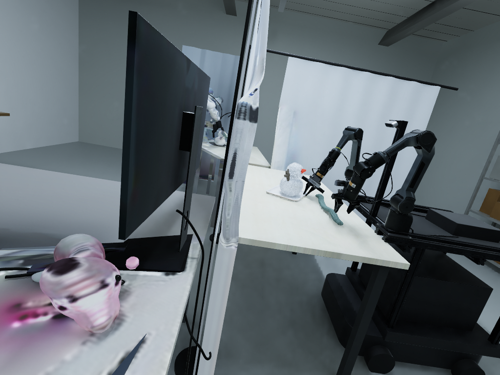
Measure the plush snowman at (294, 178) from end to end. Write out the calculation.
Actual size ≈ 19.8 cm
Opposite edges: (286, 195), (301, 165)
Size in the image = √((301 − 286)² + (195 − 165)²) = 34 px
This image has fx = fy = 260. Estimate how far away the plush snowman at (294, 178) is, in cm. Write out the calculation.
Depth = focal length × actual size ÷ size in the image = 260 × 19.8 ÷ 34 = 151.4 cm
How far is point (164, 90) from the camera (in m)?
0.510
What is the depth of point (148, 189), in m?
0.514
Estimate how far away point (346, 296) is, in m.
1.638
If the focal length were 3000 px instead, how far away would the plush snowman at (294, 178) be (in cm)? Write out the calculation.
Depth = focal length × actual size ÷ size in the image = 3000 × 19.8 ÷ 34 = 1747.1 cm
